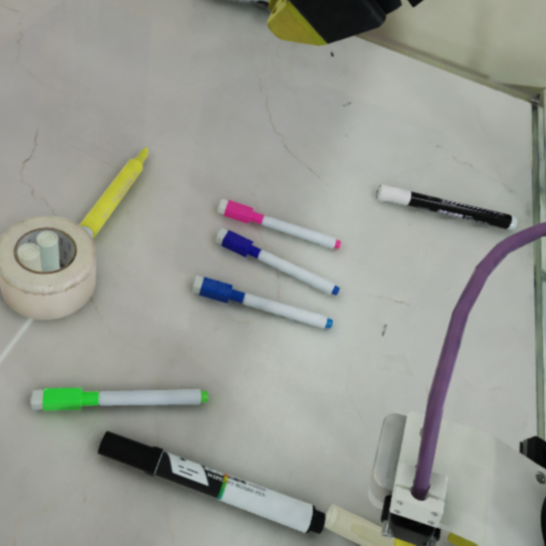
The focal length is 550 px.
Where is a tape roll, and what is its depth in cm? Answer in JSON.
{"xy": [52, 288], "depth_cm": 37.8}
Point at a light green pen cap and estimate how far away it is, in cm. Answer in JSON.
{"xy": [51, 399], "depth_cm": 35.5}
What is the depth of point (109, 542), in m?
0.322
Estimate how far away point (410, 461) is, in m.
0.261
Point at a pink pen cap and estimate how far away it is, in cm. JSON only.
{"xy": [233, 207], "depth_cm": 49.8}
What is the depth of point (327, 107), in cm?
64.7
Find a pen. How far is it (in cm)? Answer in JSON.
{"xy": [248, 502], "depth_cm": 33.8}
